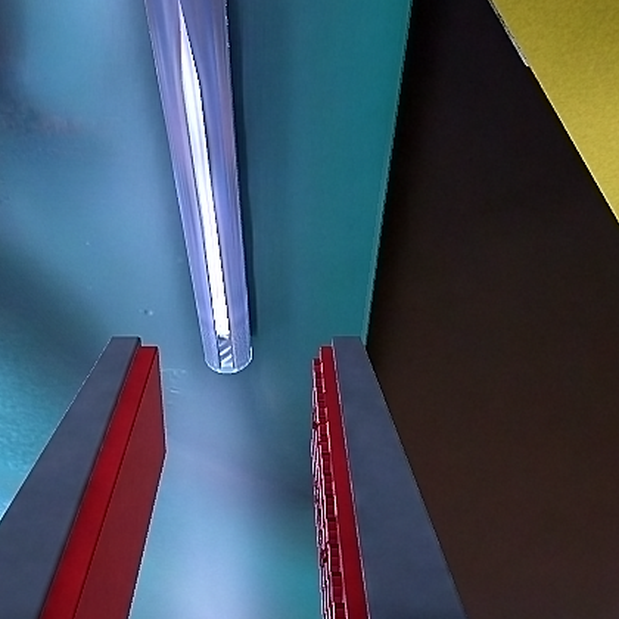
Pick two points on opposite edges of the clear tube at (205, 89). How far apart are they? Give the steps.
Physical size ~ 1.5 cm
Opposite edges: (160, 97), (231, 85)
Size in pixels = sqrt((231 - 160)**2 + (97 - 85)**2) = 72 px
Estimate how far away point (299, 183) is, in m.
0.177
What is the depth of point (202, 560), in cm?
28.8
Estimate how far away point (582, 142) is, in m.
0.681
